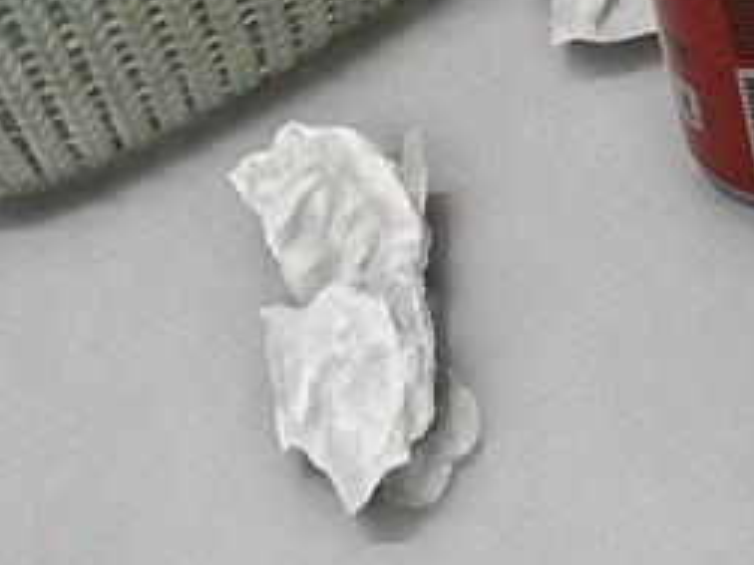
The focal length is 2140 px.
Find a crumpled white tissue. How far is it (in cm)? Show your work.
Location: (318, 180)
Edge pixels: (321, 126), (392, 502)
Apparent size = sqrt((392 - 321)^2 + (502 - 126)^2) = 383 px
Actual size ≈ 8.8 cm
Depth = focal length * actual size / apparent size = 2140 * 8.8 / 383 = 49.2 cm
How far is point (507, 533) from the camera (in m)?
0.433
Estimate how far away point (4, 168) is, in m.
0.541
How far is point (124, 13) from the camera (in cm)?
52.1
